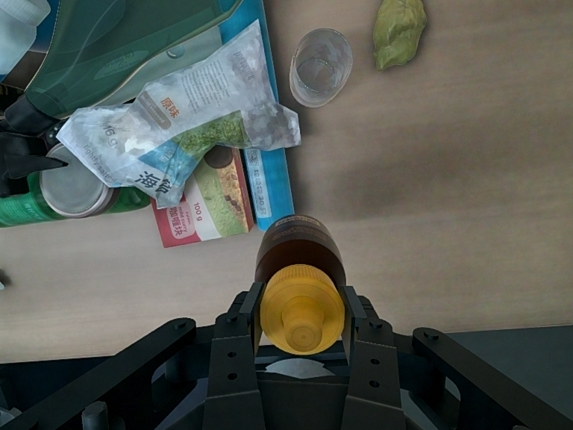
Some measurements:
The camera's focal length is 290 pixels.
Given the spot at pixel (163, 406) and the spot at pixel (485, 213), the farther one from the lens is the spot at pixel (485, 213).
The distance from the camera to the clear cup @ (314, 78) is 291 mm.
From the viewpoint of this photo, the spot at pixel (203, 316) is 370 mm away.
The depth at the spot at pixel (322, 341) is 136 mm.
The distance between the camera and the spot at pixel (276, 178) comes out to 283 mm.
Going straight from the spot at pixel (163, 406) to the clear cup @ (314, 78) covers 291 mm.
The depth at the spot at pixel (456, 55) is 289 mm.
